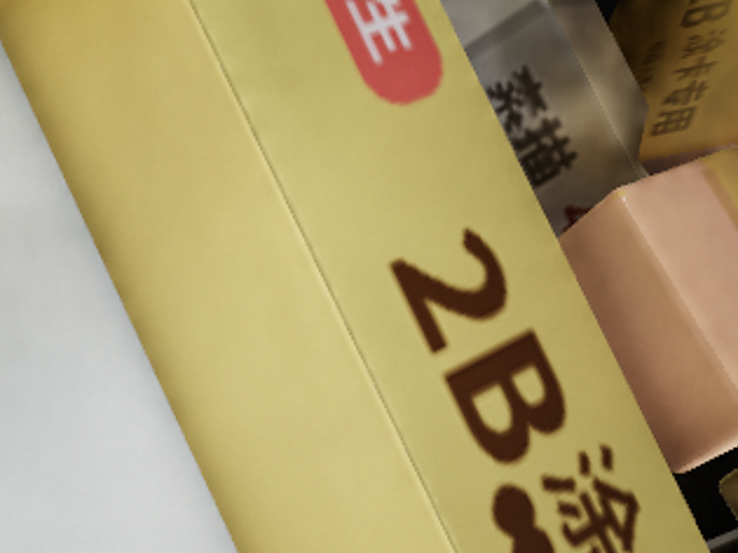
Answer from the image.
What is the distance between the camera and point [219, 544]? [m] Number only.
Answer:
0.19
What is the distance between the camera and point [162, 132]? [m] Number only.
Answer:
0.18
What is the distance between the camera and point [504, 144]? [m] Number only.
Answer:
0.19
What is the distance between the camera and point [287, 158]? [m] Number only.
Answer:
0.17
